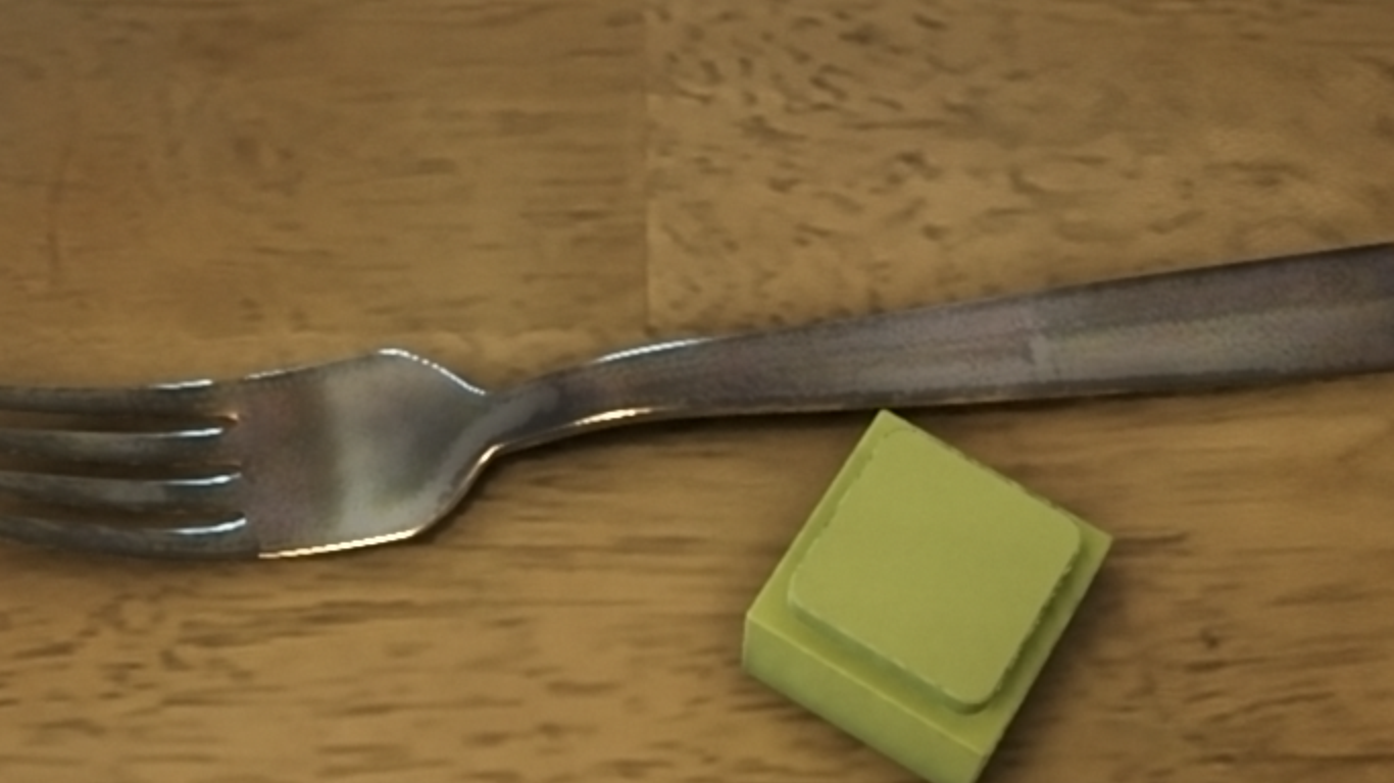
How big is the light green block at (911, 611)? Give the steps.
True span ≈ 3.7 cm
Edges: (843, 729), (993, 470)
Span in pixels = sqrt((993 - 843)^2 + (729 - 470)^2) = 299 px
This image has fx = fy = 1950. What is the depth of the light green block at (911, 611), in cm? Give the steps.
Depth = focal length * true span / span in pixels = 1950 * 3.7 / 299 = 24.1 cm
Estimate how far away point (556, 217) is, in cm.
26.9
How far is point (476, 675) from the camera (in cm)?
24.1
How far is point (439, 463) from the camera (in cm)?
24.8
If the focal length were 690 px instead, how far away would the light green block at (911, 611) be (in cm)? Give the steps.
Depth = focal length * true span / span in pixels = 690 * 3.7 / 299 = 8.5 cm
